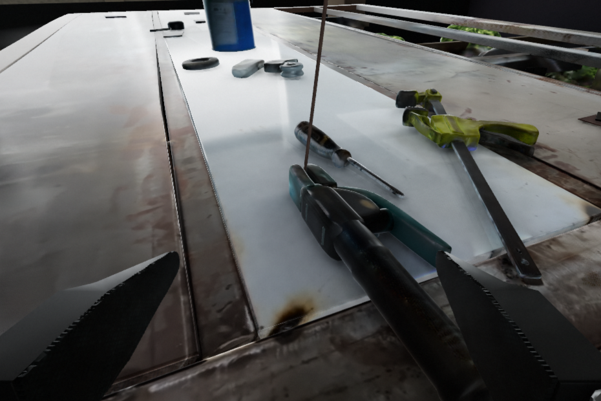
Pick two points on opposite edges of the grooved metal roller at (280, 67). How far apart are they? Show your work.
Real size ~ 11.0 cm
Endpoints: (263, 67), (303, 67)
Size in pixels = 303 - 263 = 40 px
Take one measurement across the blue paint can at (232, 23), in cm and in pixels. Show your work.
Real size ~ 15.2 cm
Endpoints: (208, 27), (251, 21)
Size in pixels = sqrt((251 - 208)**2 + (27 - 21)**2) = 43 px
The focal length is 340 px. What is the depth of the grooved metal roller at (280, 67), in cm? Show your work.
Depth = focal length * real size / size in pixels = 340 * 11.0 / 40 = 93.5 cm
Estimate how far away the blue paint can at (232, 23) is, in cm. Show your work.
Depth = focal length * real size / size in pixels = 340 * 15.2 / 43 = 120.2 cm
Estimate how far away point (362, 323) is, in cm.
25.9
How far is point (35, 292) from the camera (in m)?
0.28
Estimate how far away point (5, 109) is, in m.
0.69
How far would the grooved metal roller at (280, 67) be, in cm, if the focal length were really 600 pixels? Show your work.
Depth = focal length * real size / size in pixels = 600 * 11.0 / 40 = 165.0 cm
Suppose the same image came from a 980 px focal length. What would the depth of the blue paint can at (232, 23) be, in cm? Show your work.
Depth = focal length * real size / size in pixels = 980 * 15.2 / 43 = 346.4 cm
